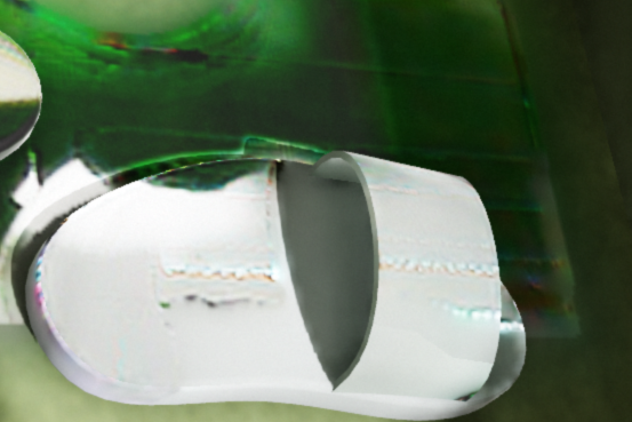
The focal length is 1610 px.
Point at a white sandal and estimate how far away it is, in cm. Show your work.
Position in the image: (359, 328)
Edges: (31, 265), (508, 293)
Size in the image = sqrt((508 - 31)^2 + (293 - 265)^2) = 478 px
Physical size ≈ 18.7 cm
Depth = focal length * physical size / size in the image = 1610 * 18.7 / 478 = 63.0 cm
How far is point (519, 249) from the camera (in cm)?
71.6
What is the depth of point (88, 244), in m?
0.611
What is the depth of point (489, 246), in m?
0.638
